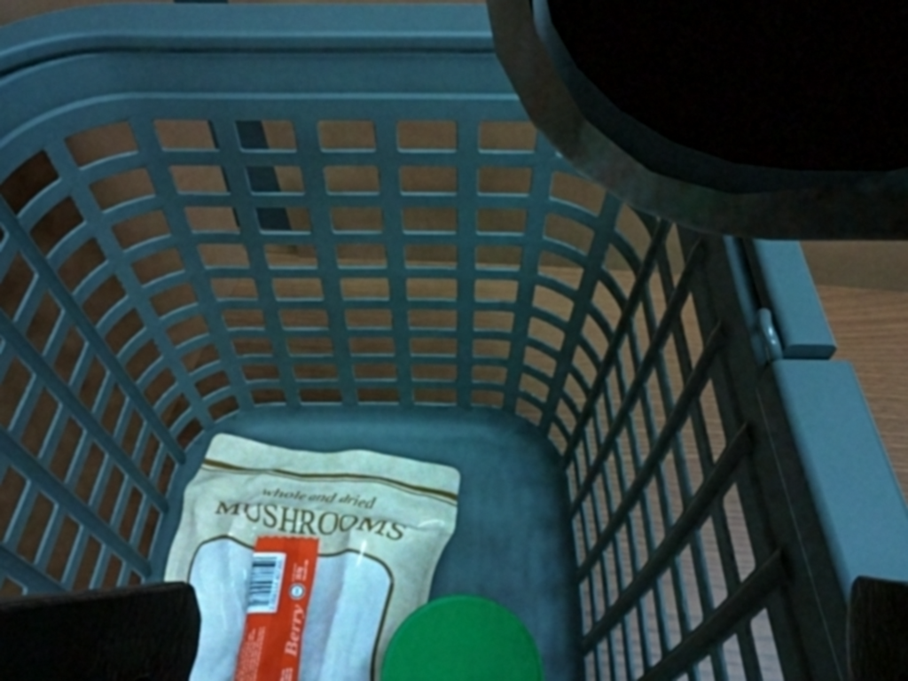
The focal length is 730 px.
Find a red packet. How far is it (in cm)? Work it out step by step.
Location: (257, 657)
Edges: (248, 604), (306, 613)
Span in pixels = sqrt((306 - 248)^2 + (613 - 604)^2) = 59 px
Real span: about 2.9 cm
Distance from the camera = focal length * real span / span in pixels = 730 * 2.9 / 59 = 35.9 cm
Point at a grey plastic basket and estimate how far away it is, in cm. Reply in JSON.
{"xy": [825, 535], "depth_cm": 15.7}
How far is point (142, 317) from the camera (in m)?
0.366
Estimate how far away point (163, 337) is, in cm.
38.2
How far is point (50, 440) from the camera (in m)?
0.308
